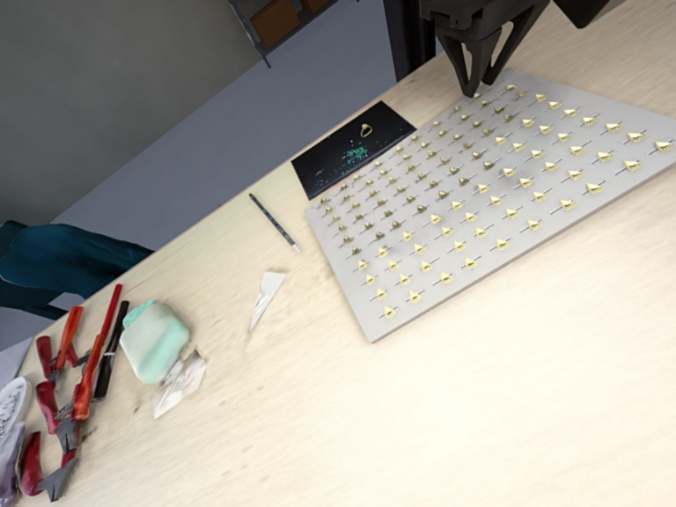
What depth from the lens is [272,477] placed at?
20.0 cm

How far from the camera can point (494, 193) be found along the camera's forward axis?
8.71 inches

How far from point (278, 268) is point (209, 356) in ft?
0.44

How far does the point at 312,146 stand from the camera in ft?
1.29

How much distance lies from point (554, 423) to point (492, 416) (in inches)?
1.36

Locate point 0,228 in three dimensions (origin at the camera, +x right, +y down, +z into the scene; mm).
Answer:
(-989, -73, 678)

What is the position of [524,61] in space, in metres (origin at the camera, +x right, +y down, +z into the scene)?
(0.238, -0.246, 0.296)

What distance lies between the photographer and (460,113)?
0.926ft

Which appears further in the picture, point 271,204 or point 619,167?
point 271,204

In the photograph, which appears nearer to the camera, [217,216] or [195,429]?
[195,429]

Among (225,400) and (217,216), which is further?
(217,216)

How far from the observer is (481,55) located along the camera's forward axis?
21.3cm

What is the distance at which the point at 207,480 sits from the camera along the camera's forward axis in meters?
0.22

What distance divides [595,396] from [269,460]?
25.2 cm

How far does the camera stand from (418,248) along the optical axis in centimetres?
22.6

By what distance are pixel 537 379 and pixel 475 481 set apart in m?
0.08

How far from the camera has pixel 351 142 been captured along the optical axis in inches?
13.94
